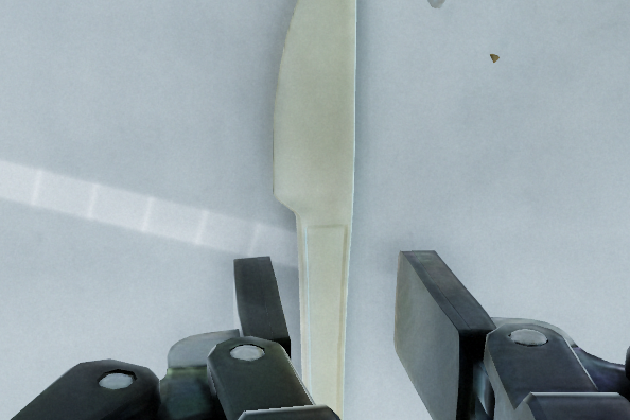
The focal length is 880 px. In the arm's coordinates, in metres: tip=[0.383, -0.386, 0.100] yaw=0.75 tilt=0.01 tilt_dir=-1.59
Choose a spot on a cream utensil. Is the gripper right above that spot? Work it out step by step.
Cream utensil: pixel (312, 151)
Going straight down, the gripper lands at: (318, 270)
Gap right in the image ≈ -0.002 m
Gap up in the image ≈ 0.026 m
Image right, in the arm's axes = (cos(yaw), sin(yaw)) = (cos(0.75), sin(0.75)) = (0.732, 0.682)
Image up, in the arm's axes = (-sin(yaw), cos(yaw)) = (-0.682, 0.732)
Move = gap right × image right + gap up × image up = -0.002 × (0.732, 0.682) + 0.026 × (-0.682, 0.732) = (-0.019, 0.018) m
New position = tip + move = (0.383, -0.386) + (-0.019, 0.018) = (0.364, -0.368) m
Length of the move = √((-0.019)² + 0.018²) = 0.026 m
Lined up (within 0.02 m)? 0.026 ≥ 0.02, so no
